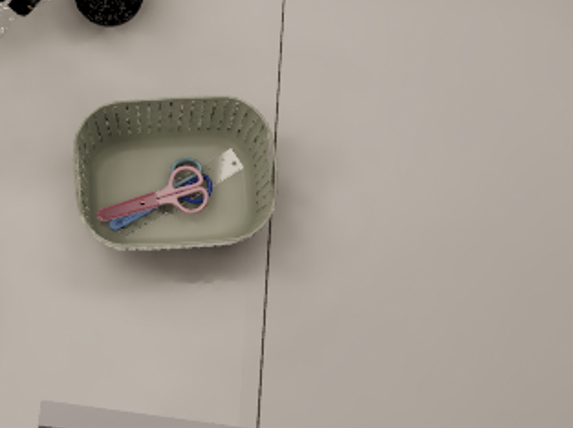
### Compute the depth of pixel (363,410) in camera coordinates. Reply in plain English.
In camera coordinates, pixel (363,410) has a depth of 2.21 metres.

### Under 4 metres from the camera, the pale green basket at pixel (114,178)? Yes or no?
yes

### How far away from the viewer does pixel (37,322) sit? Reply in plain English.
From where the picture was taken, pixel (37,322) is about 2.19 metres away.

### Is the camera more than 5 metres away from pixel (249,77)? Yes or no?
no

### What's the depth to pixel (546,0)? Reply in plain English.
Pixel (546,0) sits 2.35 metres from the camera.

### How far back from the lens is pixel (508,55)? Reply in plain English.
In camera coordinates, pixel (508,55) has a depth of 2.33 metres.

